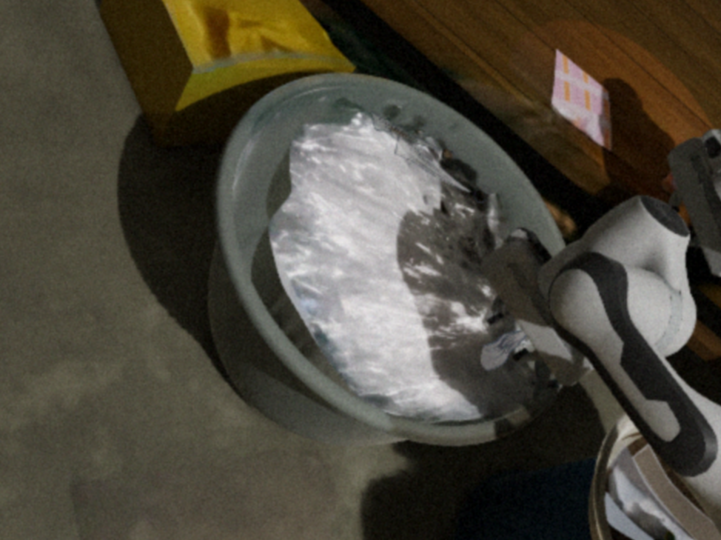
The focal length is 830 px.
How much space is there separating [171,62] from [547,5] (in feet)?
2.173

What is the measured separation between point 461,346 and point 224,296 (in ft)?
1.079

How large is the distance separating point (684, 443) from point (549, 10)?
92.6 centimetres

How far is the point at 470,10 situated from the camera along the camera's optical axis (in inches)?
53.04

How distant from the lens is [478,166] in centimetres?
137.1

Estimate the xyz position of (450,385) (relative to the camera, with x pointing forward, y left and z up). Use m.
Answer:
(1.120, -0.122, -0.156)

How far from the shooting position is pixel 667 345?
90.1cm

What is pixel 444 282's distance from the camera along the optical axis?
46.95 inches

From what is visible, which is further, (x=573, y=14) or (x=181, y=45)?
(x=573, y=14)

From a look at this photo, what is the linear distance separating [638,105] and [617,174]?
7.32 inches

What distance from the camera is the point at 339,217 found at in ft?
3.789

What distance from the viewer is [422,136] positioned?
1364 mm

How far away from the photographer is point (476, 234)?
1303 millimetres

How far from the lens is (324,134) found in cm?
119.1

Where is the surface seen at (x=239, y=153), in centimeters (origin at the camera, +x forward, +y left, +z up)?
(108.6, 15.7, 15.3)

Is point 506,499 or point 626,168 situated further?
point 626,168

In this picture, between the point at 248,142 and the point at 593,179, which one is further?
the point at 593,179
